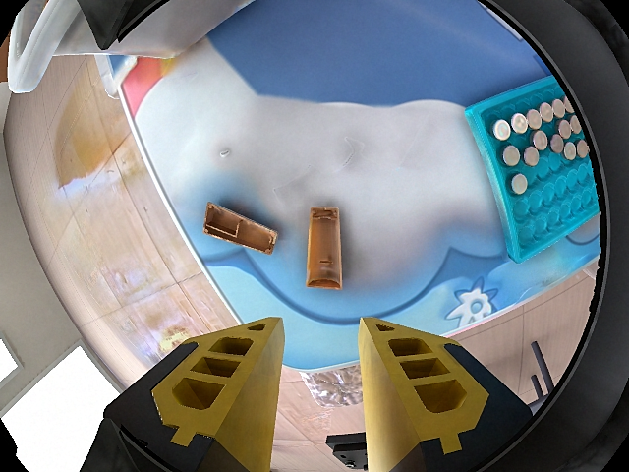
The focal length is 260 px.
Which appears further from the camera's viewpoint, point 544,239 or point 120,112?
point 120,112

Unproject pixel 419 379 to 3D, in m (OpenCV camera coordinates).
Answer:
(0.024, 0.033, 0.049)

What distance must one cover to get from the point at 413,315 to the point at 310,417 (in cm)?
127.4

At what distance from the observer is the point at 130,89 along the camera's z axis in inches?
5.55

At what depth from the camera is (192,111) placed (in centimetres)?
13.9

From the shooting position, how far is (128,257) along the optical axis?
94.9cm

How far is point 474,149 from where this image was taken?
11.5 centimetres

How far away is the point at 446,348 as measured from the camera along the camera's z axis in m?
0.061

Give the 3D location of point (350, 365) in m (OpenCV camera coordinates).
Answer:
(0.028, 0.101, 0.182)

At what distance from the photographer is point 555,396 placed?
0.8cm

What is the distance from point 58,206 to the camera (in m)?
1.003

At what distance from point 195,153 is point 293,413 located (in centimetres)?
134.9

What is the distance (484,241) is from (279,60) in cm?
15.9

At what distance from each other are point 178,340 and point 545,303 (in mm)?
1599

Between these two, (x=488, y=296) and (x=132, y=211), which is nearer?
(x=488, y=296)

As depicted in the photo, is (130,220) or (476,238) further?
(130,220)

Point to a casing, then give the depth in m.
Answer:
(214, 225), 0.155 m

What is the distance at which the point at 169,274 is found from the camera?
0.915 meters
